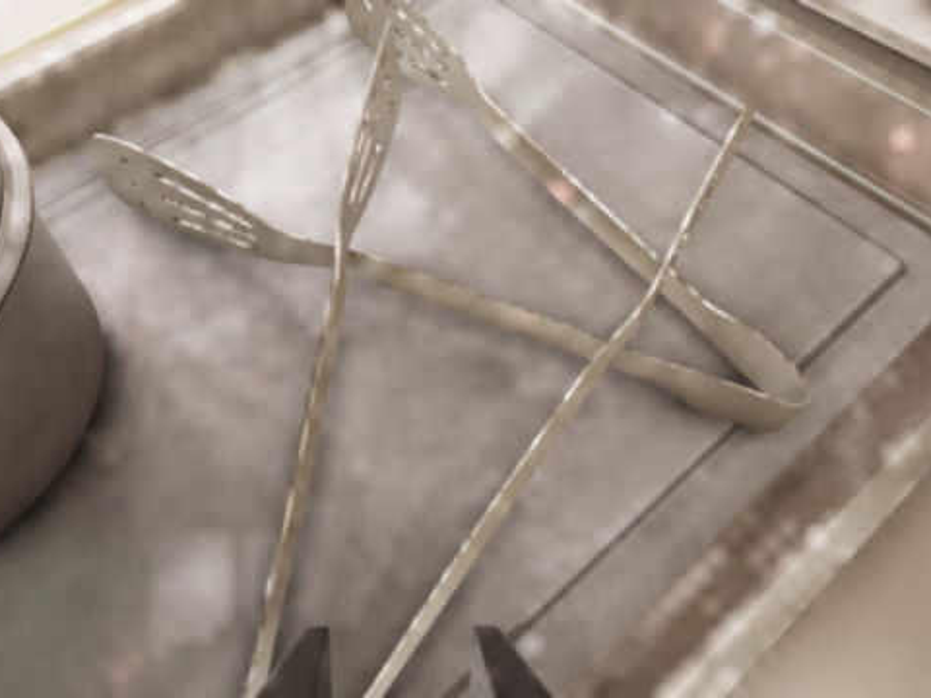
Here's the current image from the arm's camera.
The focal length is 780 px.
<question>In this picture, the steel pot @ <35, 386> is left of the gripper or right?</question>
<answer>left</answer>
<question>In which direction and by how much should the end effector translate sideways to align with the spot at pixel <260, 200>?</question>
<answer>63 mm left</answer>
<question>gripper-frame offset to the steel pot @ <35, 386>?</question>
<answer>124 mm left, 39 mm down and 166 mm forward</answer>
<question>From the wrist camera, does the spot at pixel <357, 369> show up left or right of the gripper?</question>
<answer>left</answer>
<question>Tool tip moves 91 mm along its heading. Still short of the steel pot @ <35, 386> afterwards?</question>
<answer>yes</answer>
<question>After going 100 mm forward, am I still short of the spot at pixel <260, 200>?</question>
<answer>yes</answer>
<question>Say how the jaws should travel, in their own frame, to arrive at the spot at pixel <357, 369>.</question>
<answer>15 mm left, 54 mm down and 212 mm forward</answer>
